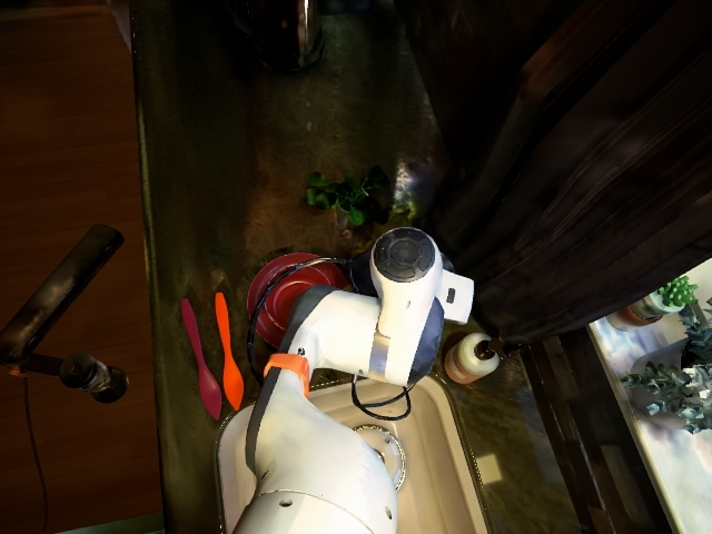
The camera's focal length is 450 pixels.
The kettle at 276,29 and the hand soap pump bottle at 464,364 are 29.9 inches apart.
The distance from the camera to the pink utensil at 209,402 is 29.6 inches.
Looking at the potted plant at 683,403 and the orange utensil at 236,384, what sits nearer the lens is the potted plant.
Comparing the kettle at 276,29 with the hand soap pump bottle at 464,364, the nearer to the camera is the hand soap pump bottle.
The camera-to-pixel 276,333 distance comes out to 31.9 inches.
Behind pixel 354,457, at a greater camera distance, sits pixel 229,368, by 17.4 inches.
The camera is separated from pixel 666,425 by 20.4 inches.
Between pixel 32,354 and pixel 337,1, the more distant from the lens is pixel 337,1.
